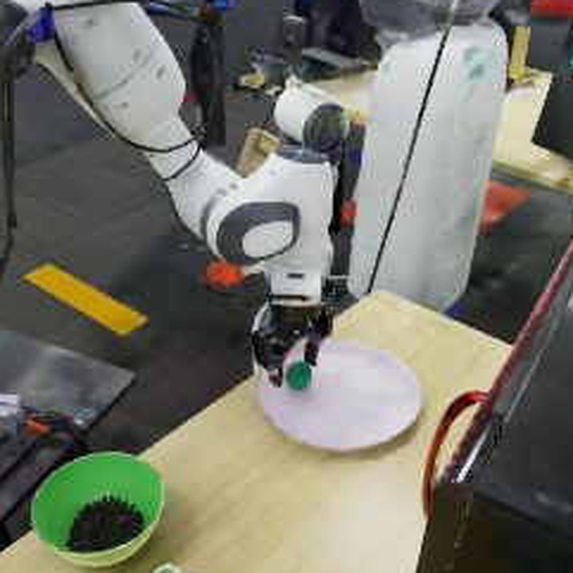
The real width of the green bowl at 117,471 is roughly 15.0 centimeters.
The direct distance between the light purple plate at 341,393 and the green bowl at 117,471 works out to 36.6 centimeters.
